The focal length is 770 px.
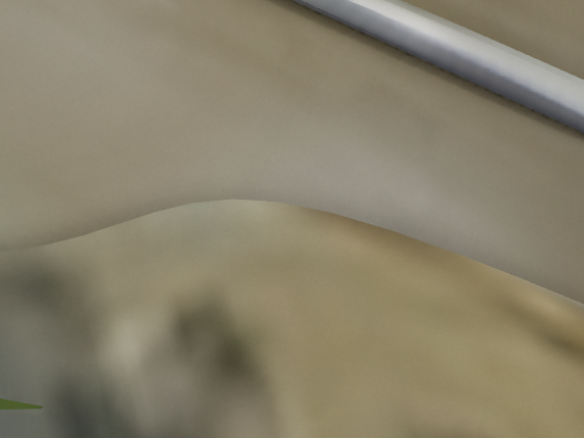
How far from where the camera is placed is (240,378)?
113 mm

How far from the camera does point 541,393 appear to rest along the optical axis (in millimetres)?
128

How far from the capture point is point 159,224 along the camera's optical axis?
12.6 centimetres

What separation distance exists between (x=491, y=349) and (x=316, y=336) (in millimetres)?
31

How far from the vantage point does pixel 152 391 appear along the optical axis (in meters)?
0.108

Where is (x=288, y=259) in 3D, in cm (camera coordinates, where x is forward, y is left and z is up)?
(13.0, 0.1, -0.7)

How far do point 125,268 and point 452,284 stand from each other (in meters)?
0.058

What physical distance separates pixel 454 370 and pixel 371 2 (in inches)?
3.23

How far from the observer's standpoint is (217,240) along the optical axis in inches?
5.02

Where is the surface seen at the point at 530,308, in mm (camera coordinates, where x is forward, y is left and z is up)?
(144, -43, -16)

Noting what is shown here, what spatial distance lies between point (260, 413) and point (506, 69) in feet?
0.326

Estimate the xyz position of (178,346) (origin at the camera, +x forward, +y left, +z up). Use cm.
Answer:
(11.4, 1.7, -1.9)

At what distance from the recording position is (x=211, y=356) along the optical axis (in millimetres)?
114

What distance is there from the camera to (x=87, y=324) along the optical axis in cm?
11.2

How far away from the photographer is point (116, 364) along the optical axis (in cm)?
11.0

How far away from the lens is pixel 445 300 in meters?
0.136
